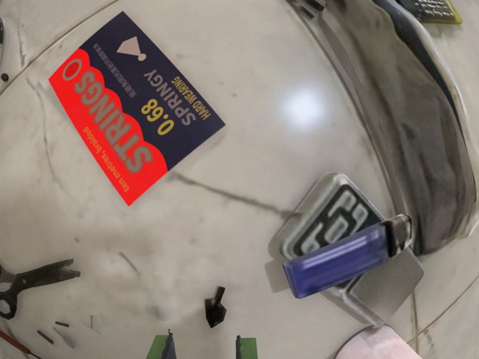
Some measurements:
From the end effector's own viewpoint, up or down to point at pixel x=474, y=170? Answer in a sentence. To be aimed dead at pixel x=474, y=170, I should move in my camera view up.
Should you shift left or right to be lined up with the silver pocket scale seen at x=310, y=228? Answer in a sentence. To bring the tool in line with the silver pocket scale seen at x=310, y=228, nudge it right.
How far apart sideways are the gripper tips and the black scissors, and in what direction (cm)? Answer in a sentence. The lateral move that lines the hand up with the black scissors is 12.8 cm left.
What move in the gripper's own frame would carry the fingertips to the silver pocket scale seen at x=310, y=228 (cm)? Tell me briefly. Go 5.7 cm right, 5.1 cm up and 4.2 cm forward.
